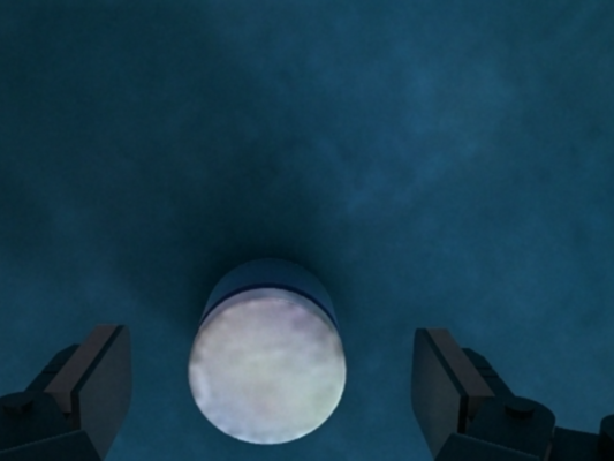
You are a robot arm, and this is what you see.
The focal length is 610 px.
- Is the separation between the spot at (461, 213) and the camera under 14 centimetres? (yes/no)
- no
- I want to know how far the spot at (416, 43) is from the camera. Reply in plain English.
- 16.8 centimetres, roughly.
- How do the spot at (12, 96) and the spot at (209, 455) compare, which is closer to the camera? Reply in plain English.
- The spot at (12, 96) is nearer.
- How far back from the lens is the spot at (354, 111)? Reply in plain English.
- The depth is 17.2 centimetres.
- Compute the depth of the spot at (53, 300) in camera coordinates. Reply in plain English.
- That's 18.0 centimetres.
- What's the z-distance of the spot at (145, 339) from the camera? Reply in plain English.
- The depth is 18.4 centimetres.
